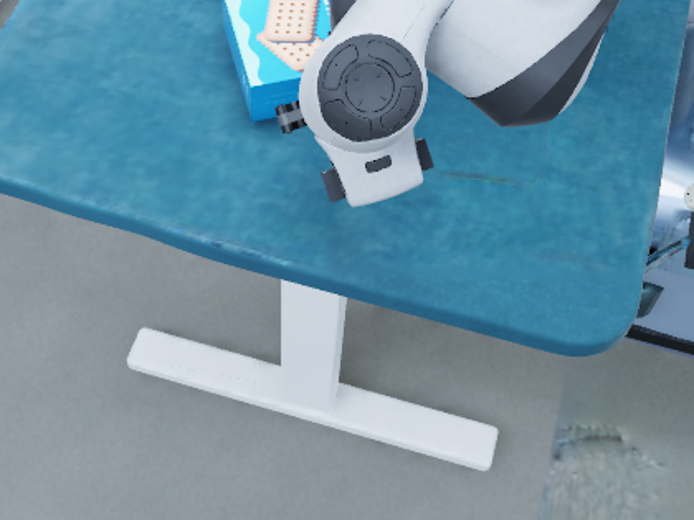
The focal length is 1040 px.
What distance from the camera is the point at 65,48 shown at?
1.083m

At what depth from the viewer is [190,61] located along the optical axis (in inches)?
42.60

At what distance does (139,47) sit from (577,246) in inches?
19.50

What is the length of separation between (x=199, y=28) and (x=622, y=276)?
20.01 inches

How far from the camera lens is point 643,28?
1140 millimetres

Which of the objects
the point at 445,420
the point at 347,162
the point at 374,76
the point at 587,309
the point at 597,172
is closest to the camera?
the point at 374,76

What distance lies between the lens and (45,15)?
1.108 meters

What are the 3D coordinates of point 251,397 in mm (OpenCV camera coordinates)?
(-150, 216, 1644)

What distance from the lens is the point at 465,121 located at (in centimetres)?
105.7

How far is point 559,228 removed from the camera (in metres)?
0.992

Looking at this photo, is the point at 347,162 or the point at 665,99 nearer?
the point at 347,162

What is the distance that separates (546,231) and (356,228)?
180mm

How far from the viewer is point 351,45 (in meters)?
0.668

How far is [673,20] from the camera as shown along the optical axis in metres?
1.149

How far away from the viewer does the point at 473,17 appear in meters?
0.701

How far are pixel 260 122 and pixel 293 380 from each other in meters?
0.615

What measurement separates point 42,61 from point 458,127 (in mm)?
436

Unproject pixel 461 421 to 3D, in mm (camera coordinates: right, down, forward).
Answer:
(179, 253, 1637)

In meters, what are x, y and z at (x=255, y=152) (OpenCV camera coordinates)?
(-0.090, -0.106, 1.022)

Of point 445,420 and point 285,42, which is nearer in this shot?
point 285,42

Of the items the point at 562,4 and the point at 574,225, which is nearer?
the point at 562,4

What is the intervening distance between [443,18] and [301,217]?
1.063ft

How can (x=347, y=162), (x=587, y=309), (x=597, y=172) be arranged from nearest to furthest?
(x=347, y=162) < (x=587, y=309) < (x=597, y=172)
